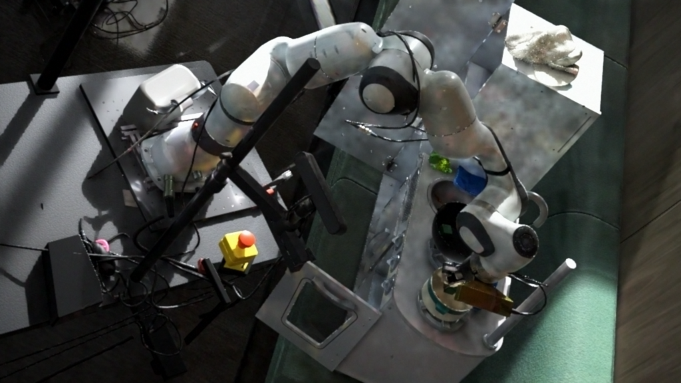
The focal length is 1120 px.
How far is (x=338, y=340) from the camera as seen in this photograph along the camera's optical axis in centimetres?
285.9

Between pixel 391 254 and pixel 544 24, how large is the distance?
0.72m

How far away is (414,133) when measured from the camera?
331.2cm

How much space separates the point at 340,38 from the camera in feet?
7.40

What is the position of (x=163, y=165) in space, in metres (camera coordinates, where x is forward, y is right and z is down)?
(2.565, -0.405, -0.059)

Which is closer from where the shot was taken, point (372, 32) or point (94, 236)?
point (372, 32)

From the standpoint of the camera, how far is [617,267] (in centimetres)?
323.3

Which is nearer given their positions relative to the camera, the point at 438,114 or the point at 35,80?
the point at 438,114

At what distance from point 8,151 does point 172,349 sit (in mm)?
930

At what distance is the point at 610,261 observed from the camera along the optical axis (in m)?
3.23

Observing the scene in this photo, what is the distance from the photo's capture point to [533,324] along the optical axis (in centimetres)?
309.1

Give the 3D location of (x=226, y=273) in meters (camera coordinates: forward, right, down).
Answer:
(2.592, -0.264, 0.190)

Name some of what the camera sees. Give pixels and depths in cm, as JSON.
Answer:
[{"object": "dark grey box", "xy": [76, 283], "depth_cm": 232.3}]

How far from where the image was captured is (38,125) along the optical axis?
254.0cm

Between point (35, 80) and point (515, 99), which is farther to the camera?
point (515, 99)

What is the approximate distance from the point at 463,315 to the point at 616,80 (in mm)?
1422

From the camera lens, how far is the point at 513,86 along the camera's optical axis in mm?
2799

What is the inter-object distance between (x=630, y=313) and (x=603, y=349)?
0.14m
